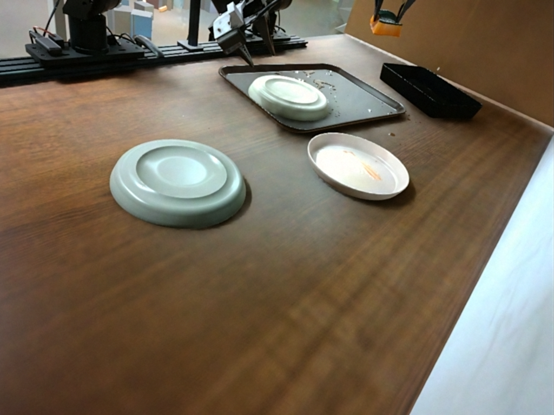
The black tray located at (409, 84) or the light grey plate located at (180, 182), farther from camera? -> The black tray.
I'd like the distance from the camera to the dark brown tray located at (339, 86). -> ~97 cm.
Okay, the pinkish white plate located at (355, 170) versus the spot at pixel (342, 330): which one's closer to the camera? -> The spot at pixel (342, 330).
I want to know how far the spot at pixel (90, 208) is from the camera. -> ~44 cm.
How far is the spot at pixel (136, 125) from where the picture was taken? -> ~61 cm.
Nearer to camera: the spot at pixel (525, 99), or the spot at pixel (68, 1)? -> The spot at pixel (68, 1).
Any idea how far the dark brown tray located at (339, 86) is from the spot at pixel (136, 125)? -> ~57 cm.
